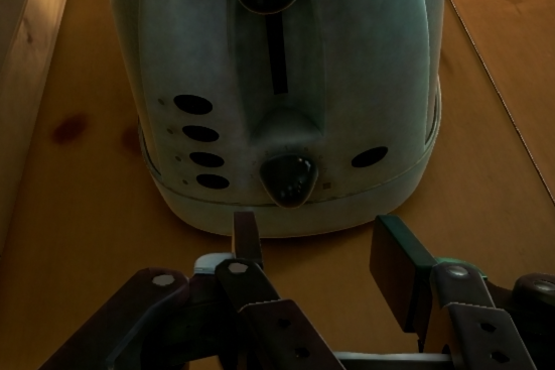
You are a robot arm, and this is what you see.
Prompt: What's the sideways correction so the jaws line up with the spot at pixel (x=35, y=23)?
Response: Left: 17.8 cm.

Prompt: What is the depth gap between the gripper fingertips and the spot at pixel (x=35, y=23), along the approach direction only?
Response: 26.1 cm.

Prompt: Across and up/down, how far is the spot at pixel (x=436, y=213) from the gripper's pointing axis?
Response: Right: 8.4 cm, down: 2.9 cm.

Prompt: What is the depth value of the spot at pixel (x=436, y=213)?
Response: 26.9 cm.

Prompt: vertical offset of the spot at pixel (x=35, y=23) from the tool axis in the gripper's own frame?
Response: Up: 6.0 cm.

